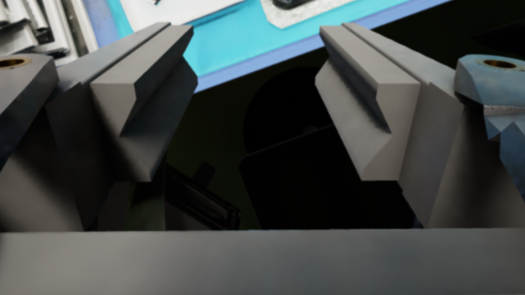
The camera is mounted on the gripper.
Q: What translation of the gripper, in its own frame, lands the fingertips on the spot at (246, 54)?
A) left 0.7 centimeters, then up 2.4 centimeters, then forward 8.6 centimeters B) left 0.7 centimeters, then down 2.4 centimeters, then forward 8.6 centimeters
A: B)
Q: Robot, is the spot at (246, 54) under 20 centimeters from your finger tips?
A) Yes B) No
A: A)
